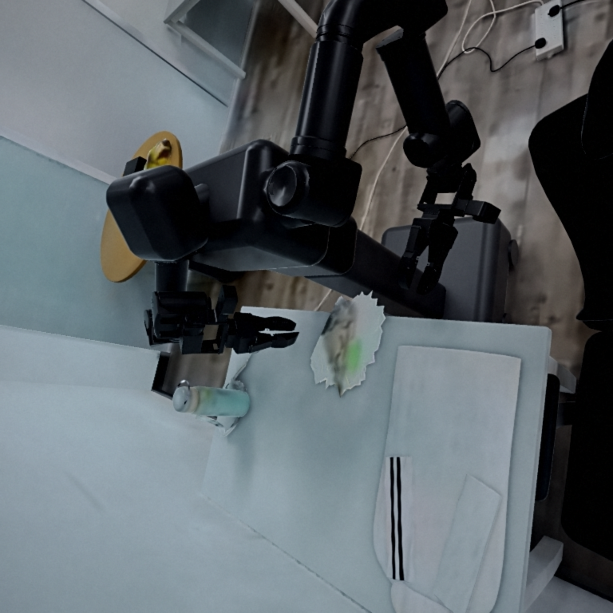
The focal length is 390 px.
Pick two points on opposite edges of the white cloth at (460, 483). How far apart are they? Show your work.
Actual size ≈ 24.7 cm
Opposite edges: (380, 476), (507, 488)
Size in the image = √((507 - 380)² + (488 - 476)²) = 128 px
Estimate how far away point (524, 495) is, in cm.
65.9
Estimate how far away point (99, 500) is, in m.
1.05
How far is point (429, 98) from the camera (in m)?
0.69
